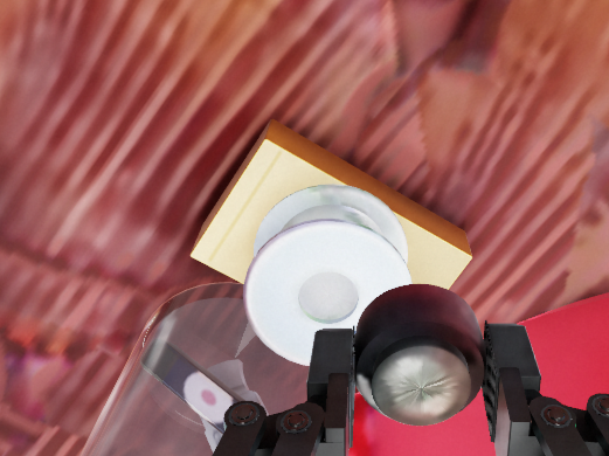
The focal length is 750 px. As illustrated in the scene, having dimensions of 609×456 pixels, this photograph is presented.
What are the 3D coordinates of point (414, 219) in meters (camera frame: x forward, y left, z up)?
(0.274, -0.041, 0.004)

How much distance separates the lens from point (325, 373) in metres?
0.157

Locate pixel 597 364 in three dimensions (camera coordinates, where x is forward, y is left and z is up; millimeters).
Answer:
(295, -116, -53)

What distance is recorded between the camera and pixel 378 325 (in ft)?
0.537

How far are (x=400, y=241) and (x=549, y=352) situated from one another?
3.32 inches

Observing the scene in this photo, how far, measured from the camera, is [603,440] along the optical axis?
0.447 ft

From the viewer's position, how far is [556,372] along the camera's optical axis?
302 mm

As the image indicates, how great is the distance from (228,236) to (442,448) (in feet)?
0.432

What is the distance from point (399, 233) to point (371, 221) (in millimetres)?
12

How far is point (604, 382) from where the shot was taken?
0.293m

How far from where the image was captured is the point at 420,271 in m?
0.280

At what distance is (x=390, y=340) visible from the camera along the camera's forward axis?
0.163 meters

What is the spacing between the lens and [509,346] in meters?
0.158
